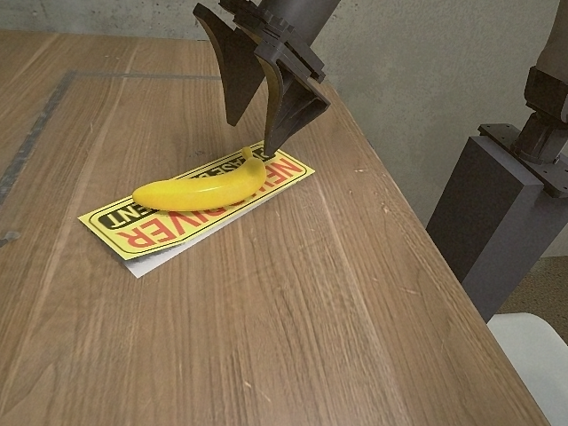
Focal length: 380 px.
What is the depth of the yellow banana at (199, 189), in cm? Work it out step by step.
True size: about 13.5 cm
Edges: (152, 208), (264, 165)
Size in pixels = sqrt((264 - 152)^2 + (208 - 165)^2) = 120 px
Depth = focal length * true size / size in pixels = 380 * 13.5 / 120 = 42.8 cm
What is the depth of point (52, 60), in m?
0.700
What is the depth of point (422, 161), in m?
1.229
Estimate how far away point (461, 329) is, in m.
0.340
